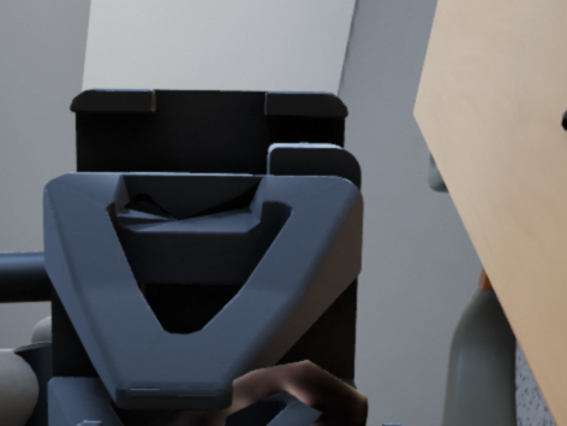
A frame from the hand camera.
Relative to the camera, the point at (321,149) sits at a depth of 0.174m.
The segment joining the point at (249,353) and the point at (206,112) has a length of 0.093m.
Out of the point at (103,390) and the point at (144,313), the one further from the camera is the point at (103,390).
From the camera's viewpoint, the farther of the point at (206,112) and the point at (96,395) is the point at (206,112).
